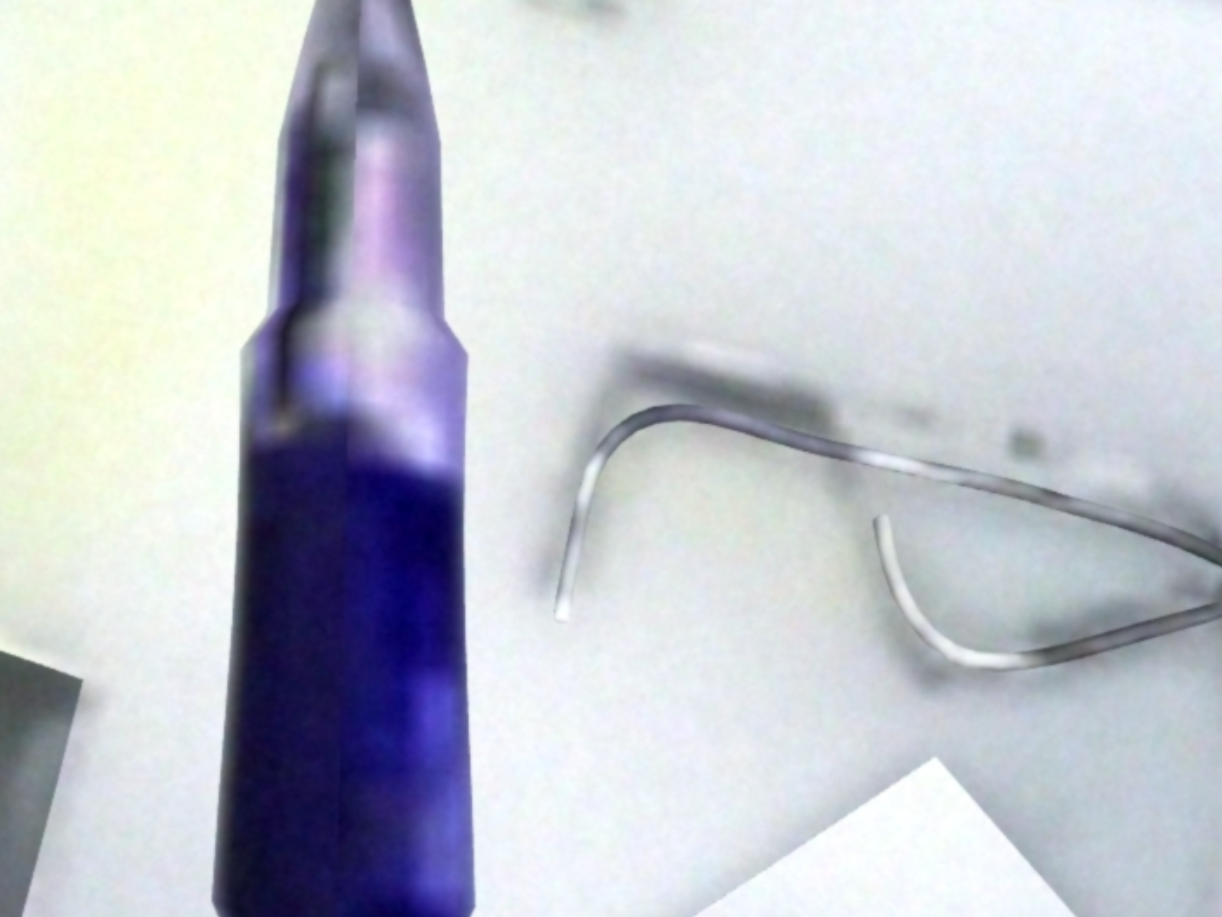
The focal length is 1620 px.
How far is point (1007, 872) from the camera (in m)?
0.23
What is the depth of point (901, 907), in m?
0.23
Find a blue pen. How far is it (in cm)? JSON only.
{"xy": [372, 869], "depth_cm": 7.6}
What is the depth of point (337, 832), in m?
0.08
